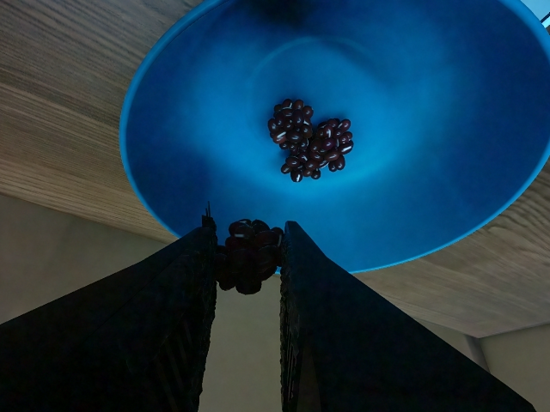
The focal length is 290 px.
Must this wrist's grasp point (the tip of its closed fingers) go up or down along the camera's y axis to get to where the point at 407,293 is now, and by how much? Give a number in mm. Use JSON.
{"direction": "down", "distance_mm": 135}

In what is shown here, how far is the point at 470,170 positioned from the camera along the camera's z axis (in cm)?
14.6

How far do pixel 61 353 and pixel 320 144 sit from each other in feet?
0.482

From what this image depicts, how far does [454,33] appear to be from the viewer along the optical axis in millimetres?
119

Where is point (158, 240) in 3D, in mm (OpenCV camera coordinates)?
(-149, 45, 375)

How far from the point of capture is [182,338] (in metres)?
0.075

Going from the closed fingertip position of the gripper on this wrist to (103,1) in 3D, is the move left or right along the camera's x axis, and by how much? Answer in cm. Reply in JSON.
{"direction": "left", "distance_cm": 8.7}

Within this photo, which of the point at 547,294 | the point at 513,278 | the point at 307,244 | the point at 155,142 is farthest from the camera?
the point at 547,294

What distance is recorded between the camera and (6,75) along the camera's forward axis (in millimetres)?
200

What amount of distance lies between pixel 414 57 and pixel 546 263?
1.383ft

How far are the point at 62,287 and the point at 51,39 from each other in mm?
233

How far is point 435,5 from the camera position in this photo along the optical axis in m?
0.112

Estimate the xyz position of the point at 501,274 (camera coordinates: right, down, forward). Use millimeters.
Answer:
(331, 100, 428)

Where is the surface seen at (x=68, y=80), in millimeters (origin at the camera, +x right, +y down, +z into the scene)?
(-143, -87, 202)

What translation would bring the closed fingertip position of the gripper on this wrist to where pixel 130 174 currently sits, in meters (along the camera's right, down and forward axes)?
(-0.051, -0.026, 0.017)

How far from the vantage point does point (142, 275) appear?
0.189ft

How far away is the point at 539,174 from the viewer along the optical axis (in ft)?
0.863

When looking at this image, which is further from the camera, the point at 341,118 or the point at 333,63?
the point at 341,118

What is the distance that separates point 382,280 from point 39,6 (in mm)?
477

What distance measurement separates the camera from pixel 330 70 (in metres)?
0.148

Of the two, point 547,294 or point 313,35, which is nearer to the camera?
point 313,35

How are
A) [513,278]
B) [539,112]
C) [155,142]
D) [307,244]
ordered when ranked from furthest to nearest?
[513,278], [155,142], [539,112], [307,244]

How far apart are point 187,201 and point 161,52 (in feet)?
0.313

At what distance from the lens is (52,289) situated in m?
0.293

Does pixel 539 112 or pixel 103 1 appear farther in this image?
pixel 103 1

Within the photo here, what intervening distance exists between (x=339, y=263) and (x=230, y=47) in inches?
5.56

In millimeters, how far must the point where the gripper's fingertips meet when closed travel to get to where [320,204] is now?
118
